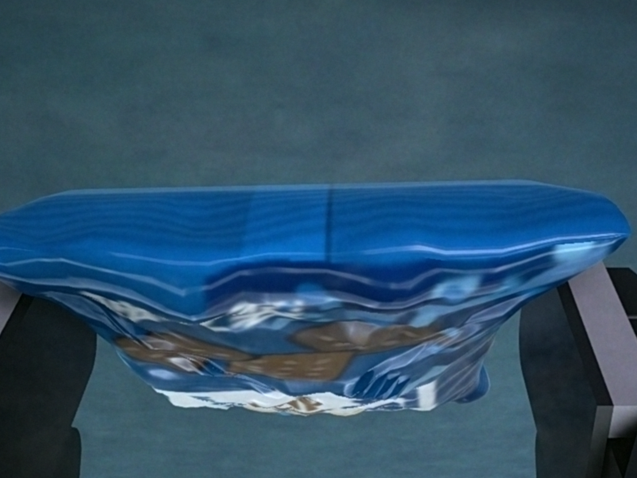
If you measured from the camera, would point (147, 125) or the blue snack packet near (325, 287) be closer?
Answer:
The blue snack packet near (325, 287).
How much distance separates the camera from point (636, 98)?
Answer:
25.2 centimeters.
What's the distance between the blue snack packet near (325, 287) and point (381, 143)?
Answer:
18.5 centimeters.
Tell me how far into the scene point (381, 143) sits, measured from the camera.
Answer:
26.9 centimeters.
